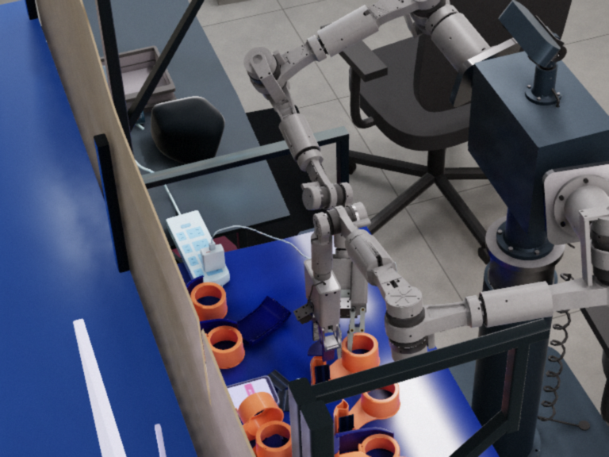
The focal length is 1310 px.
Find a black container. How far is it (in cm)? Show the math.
Location: (177, 130)
Endpoints: (152, 138), (225, 122)
Size in pixels = sqrt((225 - 152)**2 + (138 - 122)**2) = 75 px
Real size ~ 19.2 cm
Distance from the camera = focal length * real size / size in pixels = 1310 * 19.2 / 75 = 335.4 cm
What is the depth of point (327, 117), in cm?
449.6
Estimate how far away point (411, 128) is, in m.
3.69
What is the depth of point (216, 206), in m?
3.07
